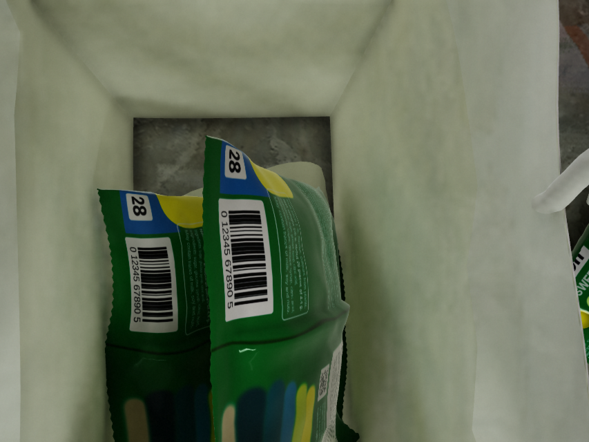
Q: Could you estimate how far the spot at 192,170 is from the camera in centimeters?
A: 37.7
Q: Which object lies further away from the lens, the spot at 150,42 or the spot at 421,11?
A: spot at 150,42
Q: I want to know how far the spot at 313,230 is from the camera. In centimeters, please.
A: 24.7
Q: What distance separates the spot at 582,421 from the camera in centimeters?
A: 11.6
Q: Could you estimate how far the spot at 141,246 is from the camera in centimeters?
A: 25.7
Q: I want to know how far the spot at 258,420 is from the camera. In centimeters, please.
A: 21.3
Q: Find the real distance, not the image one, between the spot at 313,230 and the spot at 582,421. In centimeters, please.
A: 14.1
